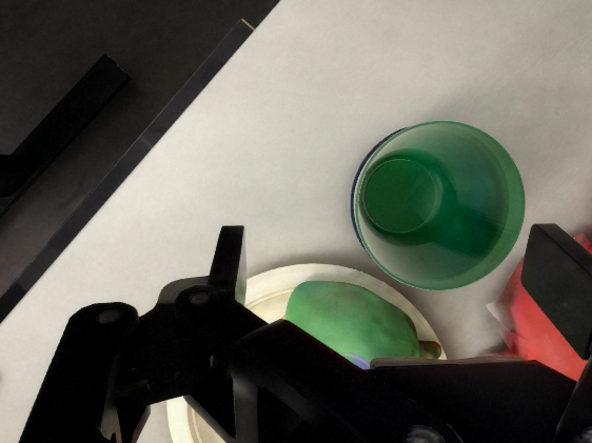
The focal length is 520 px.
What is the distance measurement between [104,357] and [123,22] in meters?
1.217

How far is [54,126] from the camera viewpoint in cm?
108.1

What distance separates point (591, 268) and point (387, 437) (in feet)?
0.282

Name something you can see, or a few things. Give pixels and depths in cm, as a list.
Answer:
- green cup (464, 215): 29.1 cm

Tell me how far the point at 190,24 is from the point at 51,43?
319 millimetres

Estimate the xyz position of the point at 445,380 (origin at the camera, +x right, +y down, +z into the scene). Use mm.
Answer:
(27, 29, 95)

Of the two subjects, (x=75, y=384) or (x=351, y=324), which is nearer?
(x=75, y=384)

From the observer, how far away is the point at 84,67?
116.5 centimetres

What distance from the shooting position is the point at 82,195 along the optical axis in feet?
3.920

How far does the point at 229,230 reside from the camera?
150mm

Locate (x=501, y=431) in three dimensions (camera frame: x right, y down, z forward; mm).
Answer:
(33, 33, 83)

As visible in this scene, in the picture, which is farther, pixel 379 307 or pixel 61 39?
pixel 61 39

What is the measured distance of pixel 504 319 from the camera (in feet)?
1.057

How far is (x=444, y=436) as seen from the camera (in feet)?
0.244

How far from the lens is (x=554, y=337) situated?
0.306m

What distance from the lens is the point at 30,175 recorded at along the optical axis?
1080 mm

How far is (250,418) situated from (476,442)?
4.0 centimetres

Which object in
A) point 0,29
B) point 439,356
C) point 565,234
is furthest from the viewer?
point 0,29
